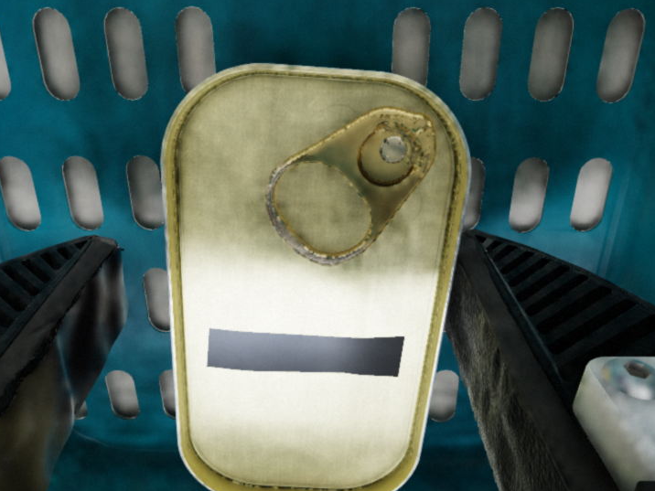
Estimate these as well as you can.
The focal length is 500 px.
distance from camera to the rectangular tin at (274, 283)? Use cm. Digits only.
10.1
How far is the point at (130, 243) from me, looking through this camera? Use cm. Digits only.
15.0
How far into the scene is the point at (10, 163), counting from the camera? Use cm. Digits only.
14.3
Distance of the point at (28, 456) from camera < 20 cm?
yes
